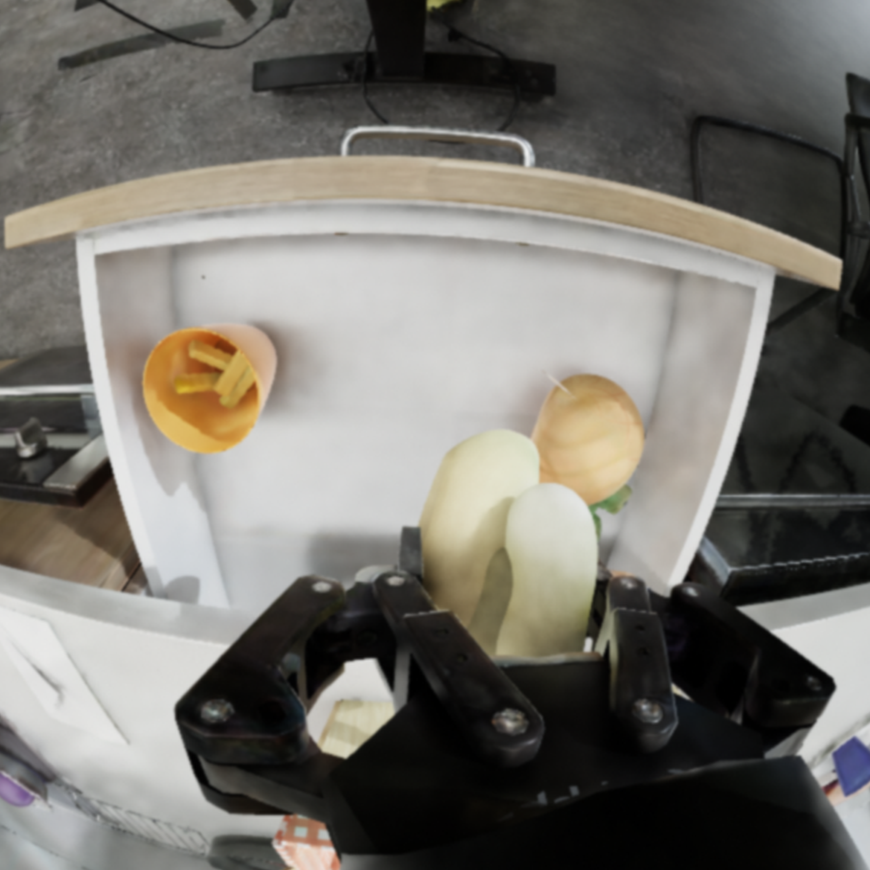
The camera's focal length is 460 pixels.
hand lateral shift for the folded white paper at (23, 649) (m; count left as positive): 0.327
wrist frame vert delta from the tool axis to the folded white paper (m; count up as positive): -0.130
the folded white paper approach depth from fingertips (m): 0.046
